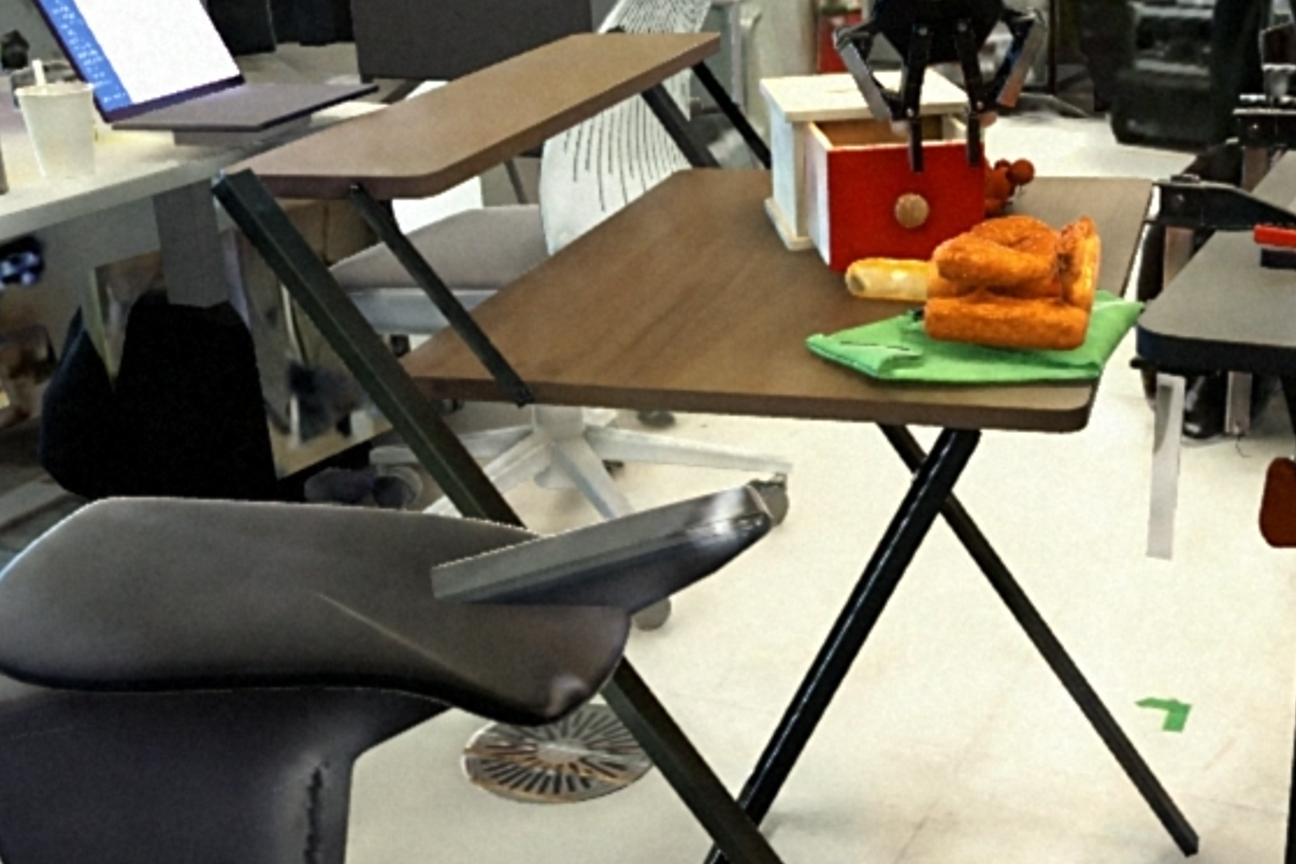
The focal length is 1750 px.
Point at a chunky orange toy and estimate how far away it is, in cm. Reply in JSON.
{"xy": [1030, 277], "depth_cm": 106.5}
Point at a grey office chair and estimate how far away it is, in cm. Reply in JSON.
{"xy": [182, 765], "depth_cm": 59.2}
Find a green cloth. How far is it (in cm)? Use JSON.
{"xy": [872, 347], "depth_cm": 108.4}
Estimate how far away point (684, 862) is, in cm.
182.9
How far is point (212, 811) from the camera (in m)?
0.601
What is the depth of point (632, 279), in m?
1.305
